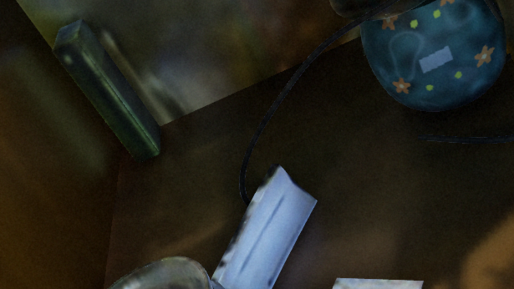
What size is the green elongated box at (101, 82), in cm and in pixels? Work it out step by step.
Actual span ≈ 13.0 cm
Edges: (62, 27), (154, 156)
Apparent span = √((154 − 62)² + (156 − 27)²) = 158 px
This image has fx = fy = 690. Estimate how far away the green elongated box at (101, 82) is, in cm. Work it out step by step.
Distance from the camera = focal length × actual span ÷ apparent span = 690 × 13.0 ÷ 158 = 56.8 cm
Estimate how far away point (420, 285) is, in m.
0.386
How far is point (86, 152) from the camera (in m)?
0.547
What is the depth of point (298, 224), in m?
0.455
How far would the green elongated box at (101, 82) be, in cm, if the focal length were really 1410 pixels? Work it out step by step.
Distance from the camera = focal length × actual span ÷ apparent span = 1410 × 13.0 ÷ 158 = 116.0 cm
